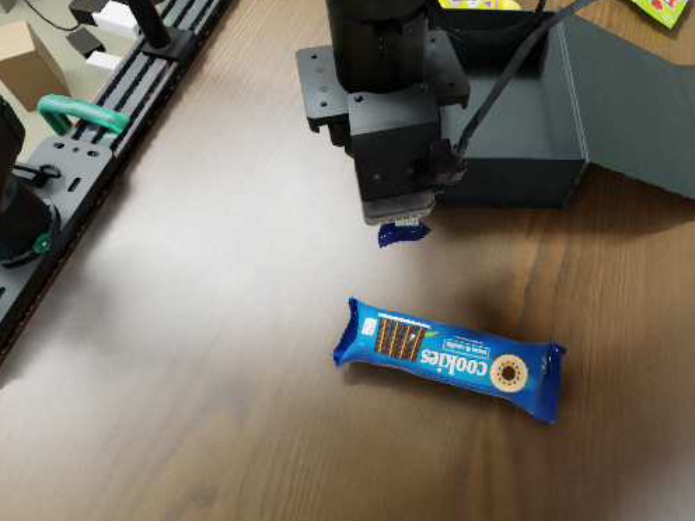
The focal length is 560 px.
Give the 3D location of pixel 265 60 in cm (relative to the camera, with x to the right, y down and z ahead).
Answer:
(-8.4, -23.2, 64.3)

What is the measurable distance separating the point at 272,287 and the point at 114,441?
0.537ft

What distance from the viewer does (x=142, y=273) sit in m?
0.541

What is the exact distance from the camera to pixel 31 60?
1497mm

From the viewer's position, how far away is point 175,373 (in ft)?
1.637

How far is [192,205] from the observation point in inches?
22.35

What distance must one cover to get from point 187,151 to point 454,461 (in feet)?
1.287

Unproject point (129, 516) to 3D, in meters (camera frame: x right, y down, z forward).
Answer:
(-0.147, 0.179, 0.458)

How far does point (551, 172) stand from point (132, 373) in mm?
393

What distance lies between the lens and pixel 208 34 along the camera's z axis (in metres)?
0.660

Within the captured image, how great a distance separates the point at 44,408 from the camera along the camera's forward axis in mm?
499

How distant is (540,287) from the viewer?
0.495 meters

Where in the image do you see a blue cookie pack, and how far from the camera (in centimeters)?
(428,339), 44.4 centimeters

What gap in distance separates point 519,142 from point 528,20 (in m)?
0.308

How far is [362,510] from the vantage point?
439mm
